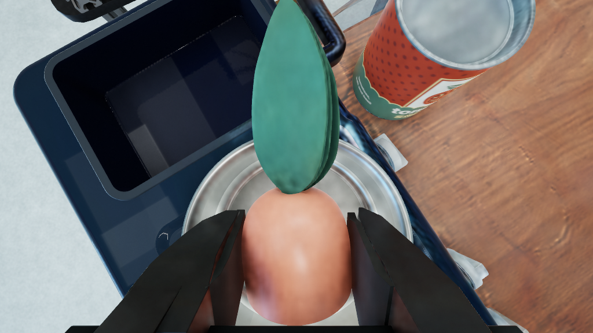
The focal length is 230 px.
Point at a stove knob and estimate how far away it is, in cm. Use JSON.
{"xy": [395, 158], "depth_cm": 15.3}
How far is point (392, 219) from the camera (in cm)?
10.6
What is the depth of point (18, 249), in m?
0.83
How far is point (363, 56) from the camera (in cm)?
15.8
